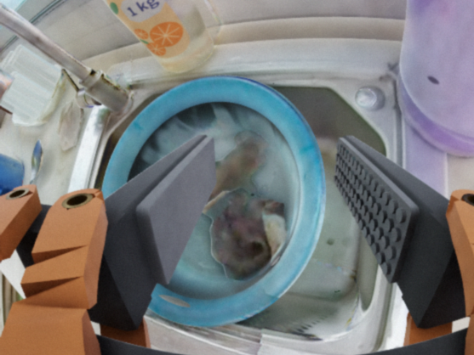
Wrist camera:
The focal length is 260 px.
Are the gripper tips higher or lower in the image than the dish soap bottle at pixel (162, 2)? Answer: lower
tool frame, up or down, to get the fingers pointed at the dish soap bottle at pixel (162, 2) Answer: up
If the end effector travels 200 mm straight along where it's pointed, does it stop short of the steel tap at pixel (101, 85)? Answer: yep
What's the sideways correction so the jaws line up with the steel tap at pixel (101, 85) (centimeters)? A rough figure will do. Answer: left 25 cm
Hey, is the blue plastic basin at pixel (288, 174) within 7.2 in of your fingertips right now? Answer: nope
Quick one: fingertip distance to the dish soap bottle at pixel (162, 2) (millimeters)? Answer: 261 mm
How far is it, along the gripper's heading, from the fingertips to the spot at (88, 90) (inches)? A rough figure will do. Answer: 9 in
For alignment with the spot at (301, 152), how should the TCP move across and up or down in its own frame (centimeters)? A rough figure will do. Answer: right 3 cm, down 4 cm
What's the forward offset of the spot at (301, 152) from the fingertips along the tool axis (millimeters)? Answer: 165 mm
